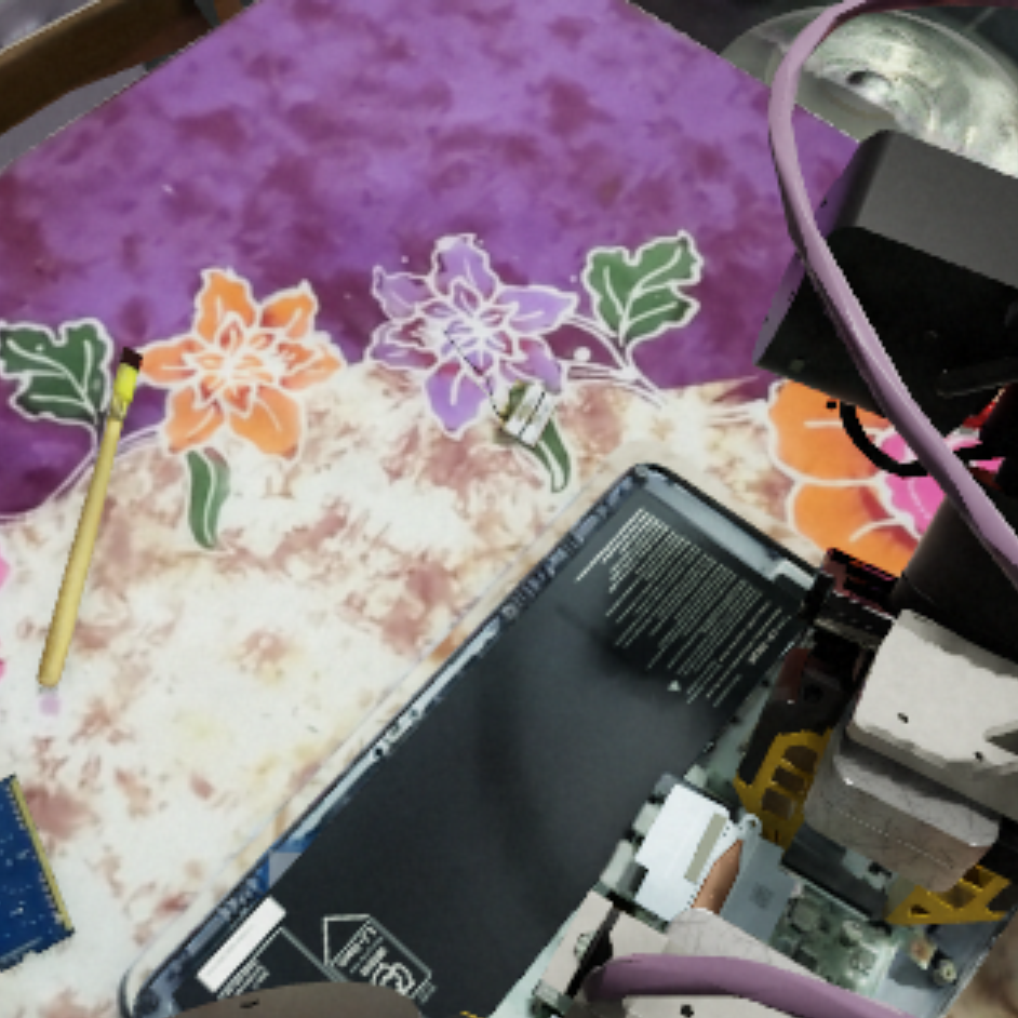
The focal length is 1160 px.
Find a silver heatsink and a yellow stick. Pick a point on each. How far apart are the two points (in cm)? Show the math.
Silver heatsink: at (753, 893), depth ~ 37.1 cm
Yellow stick: at (53, 675), depth ~ 47.0 cm
Offset in the image plane ~ 26.5 cm
Depth offset = 47.0 - 37.1 = 9.9 cm
Total distance = sqrt(offset in the image plane**2 + depth offset**2) = sqrt(26.5**2 + 9.9**2) = 28.3 cm
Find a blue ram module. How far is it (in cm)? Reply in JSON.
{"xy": [14, 919], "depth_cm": 43.3}
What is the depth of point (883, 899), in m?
0.394
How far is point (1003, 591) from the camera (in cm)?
32.9
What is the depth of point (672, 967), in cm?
20.1
